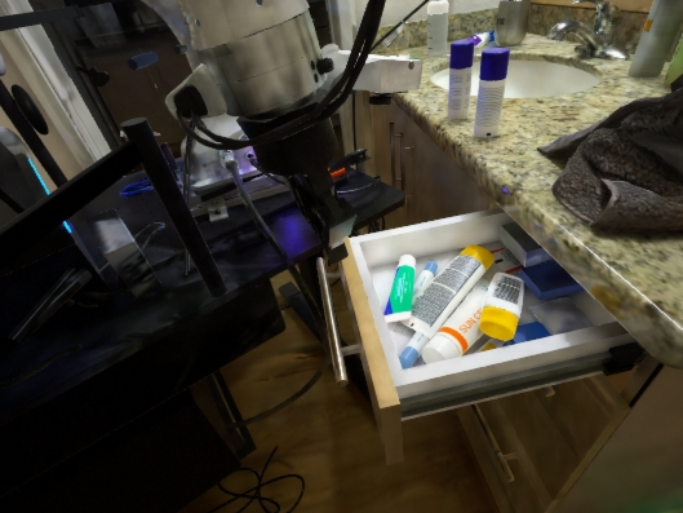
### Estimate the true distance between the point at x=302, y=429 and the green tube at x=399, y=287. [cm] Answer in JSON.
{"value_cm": 80.0}

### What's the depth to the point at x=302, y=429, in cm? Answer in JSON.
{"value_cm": 108.1}

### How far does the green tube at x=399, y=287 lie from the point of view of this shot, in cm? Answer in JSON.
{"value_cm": 47.3}

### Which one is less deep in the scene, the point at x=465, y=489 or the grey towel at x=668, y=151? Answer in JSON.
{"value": "grey towel at x=668, y=151"}

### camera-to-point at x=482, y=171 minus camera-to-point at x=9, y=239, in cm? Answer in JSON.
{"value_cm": 20.2}

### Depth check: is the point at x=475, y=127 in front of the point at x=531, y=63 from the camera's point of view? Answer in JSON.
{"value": true}

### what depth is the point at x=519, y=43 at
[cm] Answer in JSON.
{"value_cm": 100.9}

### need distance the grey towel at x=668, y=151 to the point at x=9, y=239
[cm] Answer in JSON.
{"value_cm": 60.1}

